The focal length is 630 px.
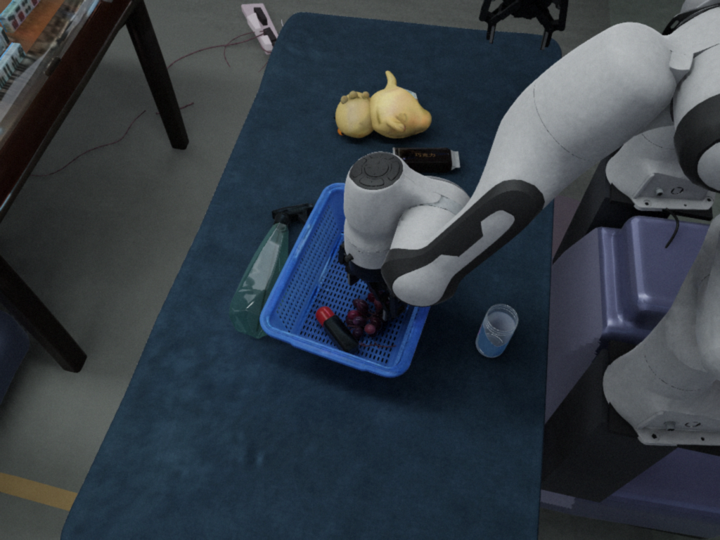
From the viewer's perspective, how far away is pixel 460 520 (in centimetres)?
97.0

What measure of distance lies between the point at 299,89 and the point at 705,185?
3.580 ft

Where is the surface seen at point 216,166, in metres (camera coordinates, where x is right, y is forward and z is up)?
(-0.535, 2.357, 0.385)

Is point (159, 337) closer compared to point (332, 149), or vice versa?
point (159, 337)

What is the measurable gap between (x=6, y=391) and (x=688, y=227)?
1.860m

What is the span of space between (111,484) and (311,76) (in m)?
0.997

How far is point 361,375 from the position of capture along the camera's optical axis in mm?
1098

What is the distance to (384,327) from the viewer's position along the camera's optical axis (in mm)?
1146

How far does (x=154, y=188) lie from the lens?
2.296 meters

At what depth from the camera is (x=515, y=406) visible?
3.516ft

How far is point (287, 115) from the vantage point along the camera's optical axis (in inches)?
56.83

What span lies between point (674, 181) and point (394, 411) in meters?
0.732

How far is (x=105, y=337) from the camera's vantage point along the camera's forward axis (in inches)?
77.51

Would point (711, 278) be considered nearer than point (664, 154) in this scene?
Yes

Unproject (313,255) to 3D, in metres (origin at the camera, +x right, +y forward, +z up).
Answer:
(-0.085, 1.167, 0.027)

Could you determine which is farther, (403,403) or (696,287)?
(403,403)

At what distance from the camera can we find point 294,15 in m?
1.643
